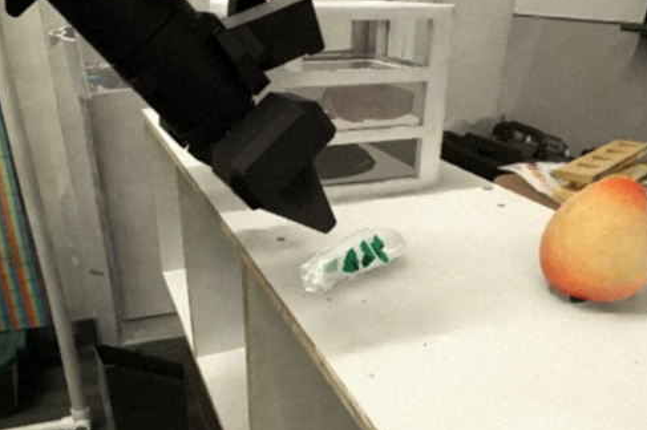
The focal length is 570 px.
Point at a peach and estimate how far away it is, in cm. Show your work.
Position in the image: (607, 216)
Edges: (576, 193), (628, 297)
Size in pixels = sqrt((628 - 576)^2 + (297 - 193)^2) = 116 px
True size ≈ 7.3 cm
Depth = focal length * true size / size in pixels = 570 * 7.3 / 116 = 35.9 cm
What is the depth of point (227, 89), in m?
0.33
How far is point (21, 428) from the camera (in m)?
1.34
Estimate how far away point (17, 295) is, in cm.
145.8
